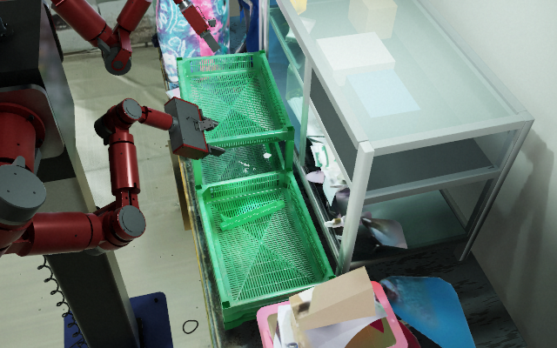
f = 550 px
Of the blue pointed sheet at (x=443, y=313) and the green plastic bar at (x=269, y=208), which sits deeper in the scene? green plastic bar
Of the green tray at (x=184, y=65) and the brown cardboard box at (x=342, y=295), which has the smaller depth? brown cardboard box
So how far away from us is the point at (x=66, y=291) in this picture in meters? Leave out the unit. 1.7
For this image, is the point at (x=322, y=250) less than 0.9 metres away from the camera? No.
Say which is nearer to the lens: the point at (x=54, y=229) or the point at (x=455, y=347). point at (x=54, y=229)
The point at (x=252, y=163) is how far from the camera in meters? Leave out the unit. 1.8
